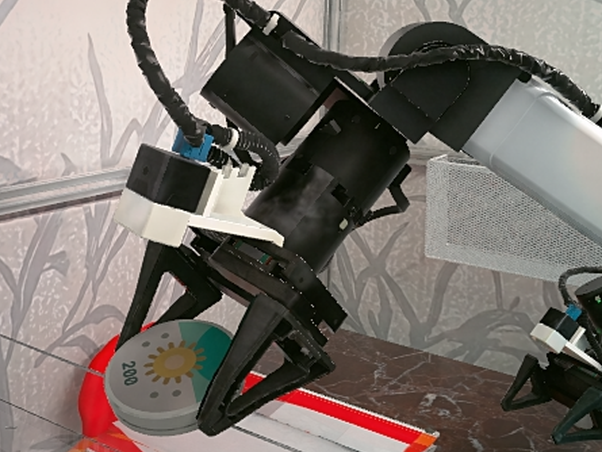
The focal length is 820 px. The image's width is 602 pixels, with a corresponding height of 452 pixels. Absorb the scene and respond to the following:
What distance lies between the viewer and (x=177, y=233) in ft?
1.40

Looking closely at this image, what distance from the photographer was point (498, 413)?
1.38 m

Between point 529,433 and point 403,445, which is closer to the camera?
point 403,445

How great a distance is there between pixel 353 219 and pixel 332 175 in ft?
0.12

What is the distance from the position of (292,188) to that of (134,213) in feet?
0.35

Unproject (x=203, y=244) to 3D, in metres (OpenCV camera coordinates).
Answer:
(-0.063, 0.012, 0.524)

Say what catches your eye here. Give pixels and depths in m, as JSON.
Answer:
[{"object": "white wire basket", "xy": [464, 256], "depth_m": 1.532}]

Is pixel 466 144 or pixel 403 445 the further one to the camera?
pixel 403 445

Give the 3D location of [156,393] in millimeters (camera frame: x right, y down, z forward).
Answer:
(-81, 93, 458)

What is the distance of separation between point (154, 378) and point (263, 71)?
0.620ft

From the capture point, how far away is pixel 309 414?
1277 mm

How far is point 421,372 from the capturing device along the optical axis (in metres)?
1.51

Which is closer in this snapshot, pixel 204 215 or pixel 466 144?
pixel 204 215

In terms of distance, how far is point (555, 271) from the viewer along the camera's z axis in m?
1.47

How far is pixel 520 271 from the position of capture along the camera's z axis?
4.793 ft

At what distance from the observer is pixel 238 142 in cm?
45.0

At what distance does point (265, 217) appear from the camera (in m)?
0.48

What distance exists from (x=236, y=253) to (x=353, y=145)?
9.7cm
